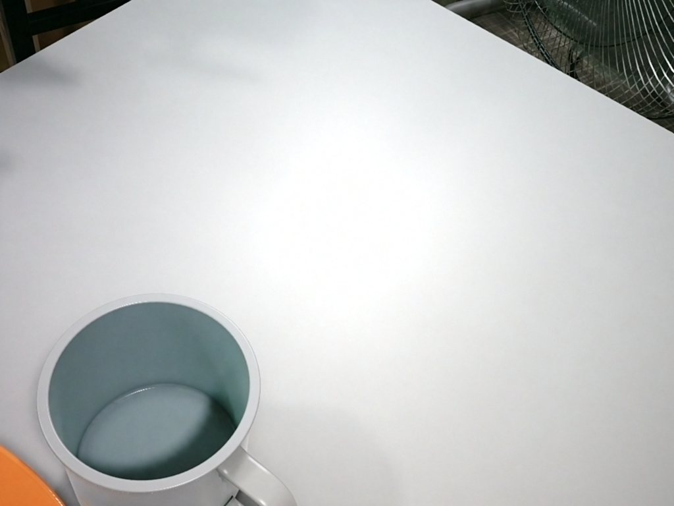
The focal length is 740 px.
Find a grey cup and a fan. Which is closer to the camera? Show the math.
Grey cup: pixel (129, 415), depth ~ 37.1 cm
Fan: pixel (626, 55), depth ~ 91.4 cm
Depths: 37.1 < 91.4
Closer to the camera: grey cup
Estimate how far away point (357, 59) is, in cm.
56.7
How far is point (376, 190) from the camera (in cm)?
49.0
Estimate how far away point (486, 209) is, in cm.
49.3
